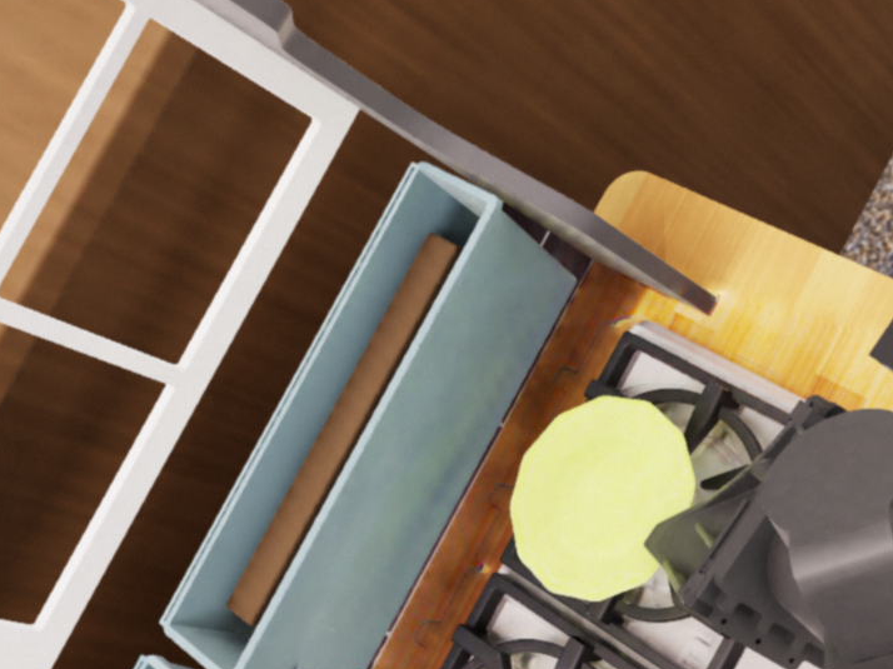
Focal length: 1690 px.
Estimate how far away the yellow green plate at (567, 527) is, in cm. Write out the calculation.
Actual size ≈ 9.8 cm
Edges: (551, 591), (647, 401)
Size in pixels = √((647 − 551)² + (591 − 401)²) = 213 px
Depth = focal length × actual size ÷ size in pixels = 1690 × 9.8 ÷ 213 = 77.8 cm
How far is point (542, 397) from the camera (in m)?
0.905
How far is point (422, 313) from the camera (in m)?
0.789
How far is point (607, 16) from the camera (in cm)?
108.2
